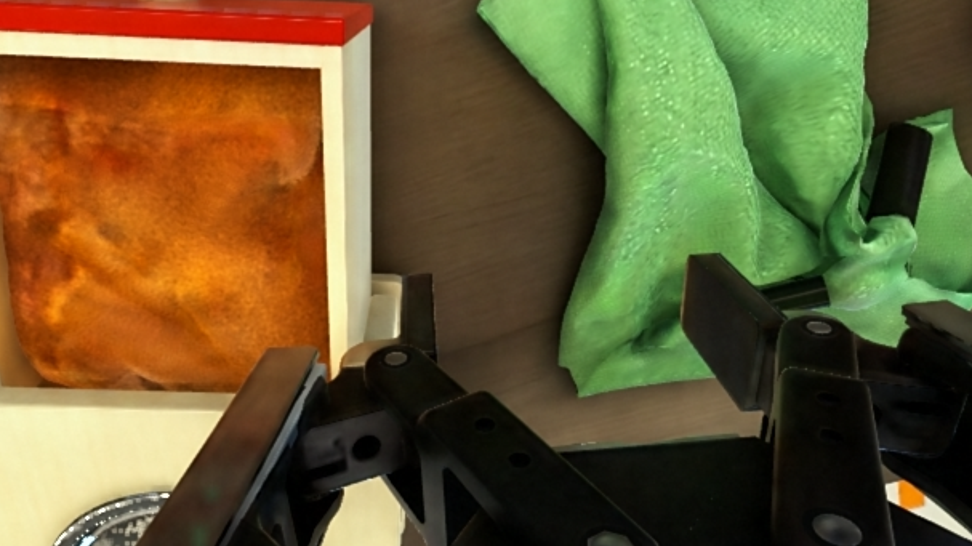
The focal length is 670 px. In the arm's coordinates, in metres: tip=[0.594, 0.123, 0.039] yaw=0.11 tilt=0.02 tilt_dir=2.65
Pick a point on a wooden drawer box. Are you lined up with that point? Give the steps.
Wooden drawer box: pixel (5, 498)
Going straight down, the gripper lands at: (507, 169)
Offset right in the picture ≈ -0.171 m
Offset up in the picture ≈ -0.066 m
Picture right, in the arm's axes = (cos(yaw), sin(yaw)) = (cos(0.11), sin(0.11)) = (0.994, 0.110)
Picture up, in the arm's axes = (-sin(yaw), cos(yaw)) = (-0.110, 0.994)
Move = offset right × picture right + offset up × picture up = -0.171 × (0.994, 0.110) + (-0.066) × (-0.110, 0.994) = (-0.163, -0.084) m
Goal = tip + move = (0.594, 0.123) + (-0.163, -0.084) = (0.431, 0.039) m
Length of the move = √((-0.163)² + (-0.084)²) = 0.183 m
Lined up (within 0.02 m)? 0.183 ≥ 0.02, so no
